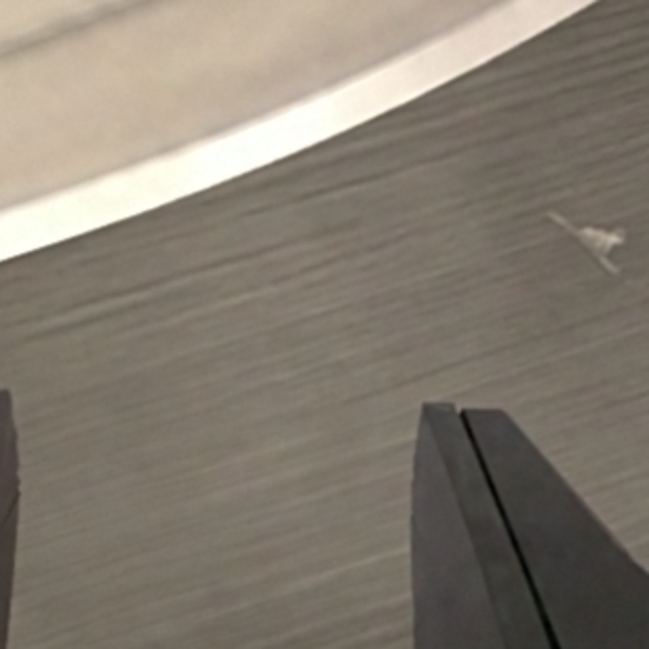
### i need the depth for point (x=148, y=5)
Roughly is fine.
Depth: 0.33 meters.

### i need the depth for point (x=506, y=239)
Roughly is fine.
Depth: 0.41 meters.

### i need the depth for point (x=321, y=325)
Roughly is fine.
Depth: 0.41 meters.

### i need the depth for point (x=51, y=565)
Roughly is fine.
Depth: 0.41 meters.

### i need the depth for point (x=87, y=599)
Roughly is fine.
Depth: 0.42 meters.

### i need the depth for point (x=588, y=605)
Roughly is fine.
Depth: 0.11 meters.

